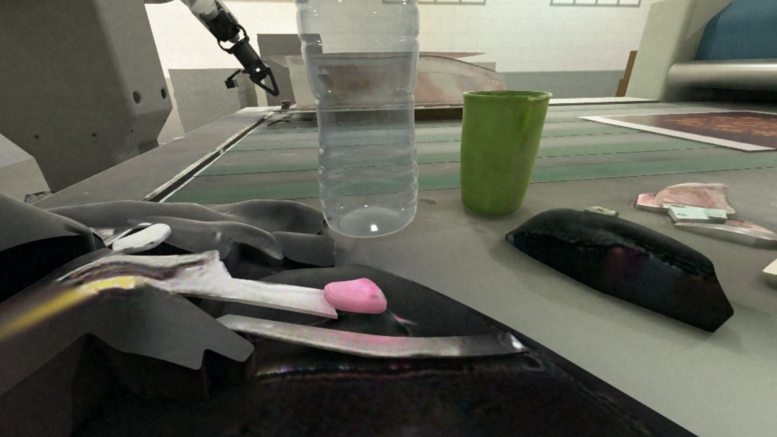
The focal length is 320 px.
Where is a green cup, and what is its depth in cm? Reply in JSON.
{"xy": [517, 122], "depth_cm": 24.8}
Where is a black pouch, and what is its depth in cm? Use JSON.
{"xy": [606, 251], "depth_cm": 19.0}
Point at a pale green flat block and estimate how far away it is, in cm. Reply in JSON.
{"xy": [706, 214], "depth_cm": 26.6}
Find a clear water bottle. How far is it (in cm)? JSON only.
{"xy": [370, 194], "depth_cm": 23.7}
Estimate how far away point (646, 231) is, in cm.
19.1
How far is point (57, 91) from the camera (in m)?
0.622
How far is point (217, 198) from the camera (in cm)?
34.1
